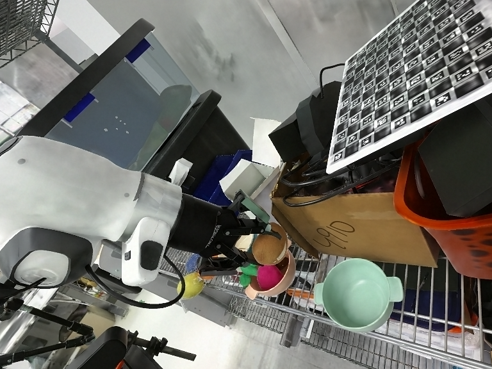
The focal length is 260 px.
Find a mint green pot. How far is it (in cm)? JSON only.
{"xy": [364, 296], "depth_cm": 47.6}
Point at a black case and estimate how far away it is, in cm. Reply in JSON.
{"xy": [488, 168], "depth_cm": 22.4}
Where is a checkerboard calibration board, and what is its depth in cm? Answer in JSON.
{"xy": [438, 47], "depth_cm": 28.5}
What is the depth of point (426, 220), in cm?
28.0
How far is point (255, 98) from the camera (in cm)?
160.9
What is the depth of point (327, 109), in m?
0.50
